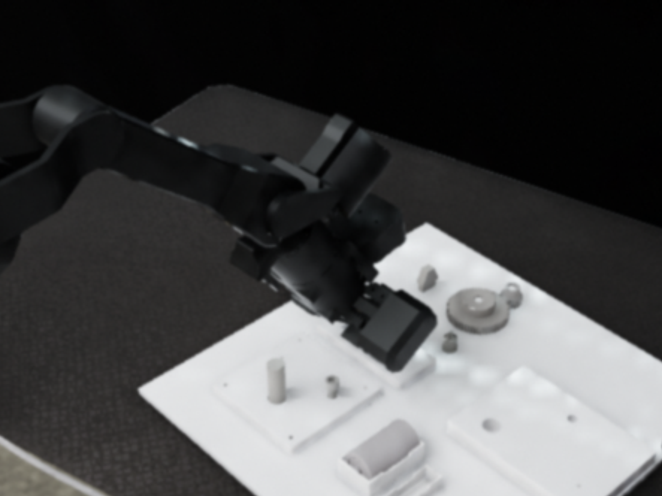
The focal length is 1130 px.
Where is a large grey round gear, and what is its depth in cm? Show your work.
Pixel: (465, 312)
Edge pixels: (446, 311), (509, 311)
Span in the image = 509 - 446 = 63 px
Actual span ≈ 6.2 cm
Distance = focal length * actual span / span in the image = 1130 * 6.2 / 63 = 111.2 cm
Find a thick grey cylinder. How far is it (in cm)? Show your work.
Pixel: (381, 460)
Edge pixels: (355, 469), (413, 429)
Span in the image = sqrt((413 - 355)^2 + (469 - 429)^2) = 70 px
Actual span ≈ 6.1 cm
Distance = focal length * actual span / span in the image = 1130 * 6.1 / 70 = 98.5 cm
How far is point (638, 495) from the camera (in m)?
0.96
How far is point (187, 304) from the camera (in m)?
1.14
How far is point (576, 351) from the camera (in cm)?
108.7
